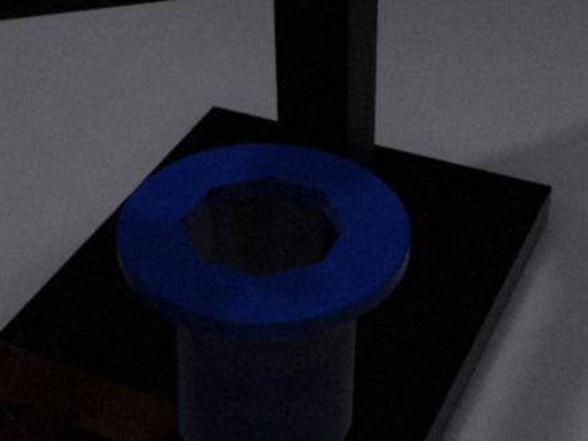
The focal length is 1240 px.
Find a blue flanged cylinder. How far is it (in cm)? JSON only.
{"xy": [264, 303], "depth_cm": 17.0}
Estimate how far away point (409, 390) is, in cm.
29.1
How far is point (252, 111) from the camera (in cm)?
41.5
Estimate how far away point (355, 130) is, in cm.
32.4
